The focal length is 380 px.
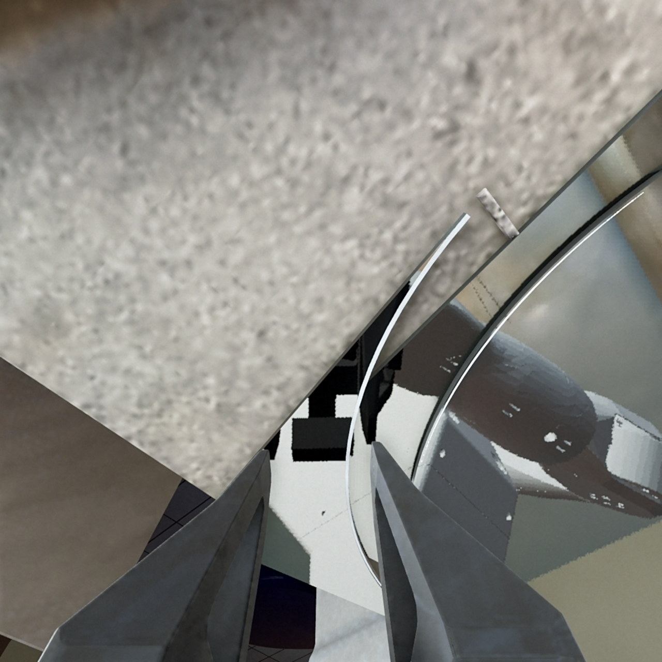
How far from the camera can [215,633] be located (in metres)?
0.10

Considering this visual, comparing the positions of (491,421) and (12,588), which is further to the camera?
(12,588)

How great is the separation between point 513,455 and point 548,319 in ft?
0.18

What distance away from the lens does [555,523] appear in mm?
156

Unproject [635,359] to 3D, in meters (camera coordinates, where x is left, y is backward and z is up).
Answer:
(-0.096, -0.121, -0.009)

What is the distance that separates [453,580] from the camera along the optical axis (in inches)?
2.59

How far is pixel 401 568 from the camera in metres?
0.11

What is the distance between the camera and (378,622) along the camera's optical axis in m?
0.34

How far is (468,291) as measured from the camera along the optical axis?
113 millimetres

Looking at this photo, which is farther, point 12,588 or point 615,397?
point 12,588

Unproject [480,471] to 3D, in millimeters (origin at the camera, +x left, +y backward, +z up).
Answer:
(-56, -143, -52)

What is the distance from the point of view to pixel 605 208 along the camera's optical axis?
0.338 ft

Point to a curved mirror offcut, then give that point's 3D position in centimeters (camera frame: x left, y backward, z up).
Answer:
(306, 444), at (0.9, -13.6, -4.0)

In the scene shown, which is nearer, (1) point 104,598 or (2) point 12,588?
(1) point 104,598

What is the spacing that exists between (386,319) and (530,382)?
0.05 meters

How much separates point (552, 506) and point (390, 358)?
0.10m

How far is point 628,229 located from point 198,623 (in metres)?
0.14

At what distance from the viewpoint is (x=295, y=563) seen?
0.544ft
